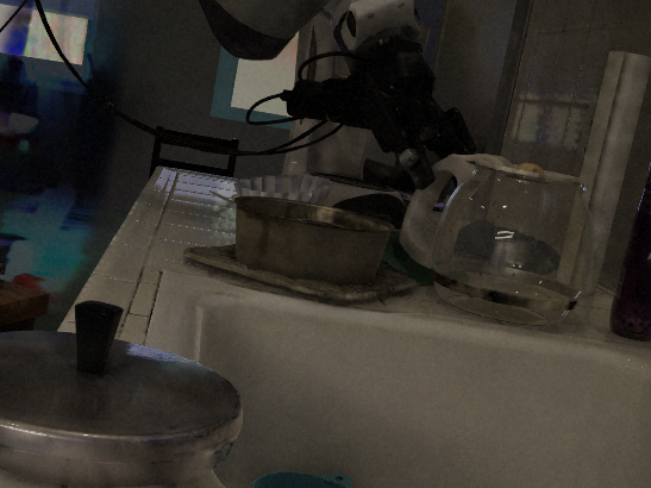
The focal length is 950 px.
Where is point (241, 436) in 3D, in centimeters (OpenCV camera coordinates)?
(-7.5, 17.2, 84.6)

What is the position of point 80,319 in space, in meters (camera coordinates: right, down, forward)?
(-0.117, 0.036, 0.449)

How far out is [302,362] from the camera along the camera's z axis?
845 mm

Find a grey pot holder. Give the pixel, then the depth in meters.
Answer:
[227,262], 0.889 meters

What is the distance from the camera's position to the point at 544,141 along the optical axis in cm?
159.7

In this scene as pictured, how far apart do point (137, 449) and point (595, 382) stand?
1.913 feet

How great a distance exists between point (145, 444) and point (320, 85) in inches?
28.18

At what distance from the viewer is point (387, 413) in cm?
86.2

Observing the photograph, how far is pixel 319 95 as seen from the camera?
106.3cm

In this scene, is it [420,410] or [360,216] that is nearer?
[420,410]

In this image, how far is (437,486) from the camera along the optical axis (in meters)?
0.877

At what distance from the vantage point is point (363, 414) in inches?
33.82

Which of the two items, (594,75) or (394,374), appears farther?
(594,75)

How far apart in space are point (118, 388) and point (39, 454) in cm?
6.2

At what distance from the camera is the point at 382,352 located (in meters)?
0.854

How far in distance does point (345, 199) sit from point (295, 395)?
0.630m

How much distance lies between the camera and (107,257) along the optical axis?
0.856m

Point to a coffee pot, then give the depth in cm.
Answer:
(492, 250), 88.8 cm
